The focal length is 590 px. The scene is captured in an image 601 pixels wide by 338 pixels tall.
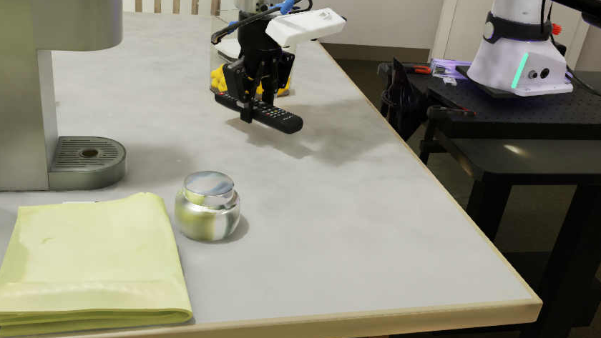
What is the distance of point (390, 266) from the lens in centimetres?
71.7

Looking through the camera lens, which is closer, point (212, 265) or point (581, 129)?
point (212, 265)

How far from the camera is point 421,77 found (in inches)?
53.27

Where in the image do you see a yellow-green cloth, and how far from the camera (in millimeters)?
[136, 271], 612 millimeters

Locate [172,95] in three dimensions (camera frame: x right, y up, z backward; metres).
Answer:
(-0.241, 0.139, -1.104)

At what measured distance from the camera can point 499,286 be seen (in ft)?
2.327

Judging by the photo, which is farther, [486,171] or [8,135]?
[486,171]

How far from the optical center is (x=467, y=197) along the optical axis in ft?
8.050

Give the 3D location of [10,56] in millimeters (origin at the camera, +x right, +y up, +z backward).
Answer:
(-339, 131, -674)

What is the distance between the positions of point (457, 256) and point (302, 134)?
1.214ft

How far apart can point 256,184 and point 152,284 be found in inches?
11.10

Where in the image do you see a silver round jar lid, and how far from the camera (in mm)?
(200, 182), 718 mm

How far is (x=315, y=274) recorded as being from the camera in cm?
68.6

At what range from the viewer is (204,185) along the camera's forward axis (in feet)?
2.340

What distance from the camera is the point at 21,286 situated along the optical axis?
565mm

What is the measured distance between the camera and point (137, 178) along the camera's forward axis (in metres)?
0.826

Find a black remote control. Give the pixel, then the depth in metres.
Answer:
(287, 126), 0.900 metres

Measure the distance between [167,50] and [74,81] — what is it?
27.8 cm

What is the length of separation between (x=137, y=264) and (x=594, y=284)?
54.67 inches

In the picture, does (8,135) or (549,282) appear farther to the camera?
(549,282)
